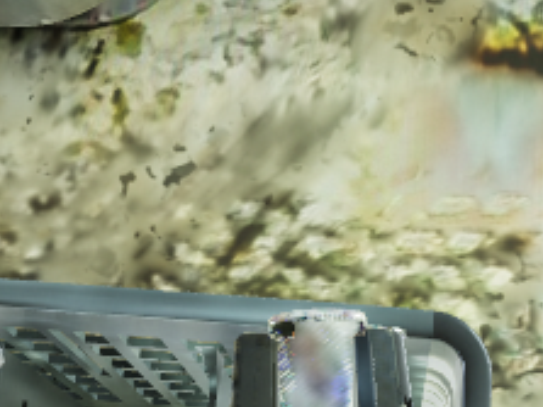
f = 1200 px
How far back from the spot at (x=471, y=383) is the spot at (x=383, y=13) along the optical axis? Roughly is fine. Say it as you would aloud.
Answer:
Seven inches.
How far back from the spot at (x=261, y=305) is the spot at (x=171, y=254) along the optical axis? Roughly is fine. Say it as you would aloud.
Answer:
Six inches.
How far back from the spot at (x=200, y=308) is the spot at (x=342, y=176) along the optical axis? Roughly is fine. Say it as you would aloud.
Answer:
Six inches.
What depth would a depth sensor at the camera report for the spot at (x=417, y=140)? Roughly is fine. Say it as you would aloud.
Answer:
Sixteen inches.
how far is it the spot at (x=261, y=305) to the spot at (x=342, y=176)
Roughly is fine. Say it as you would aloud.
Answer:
Six inches.
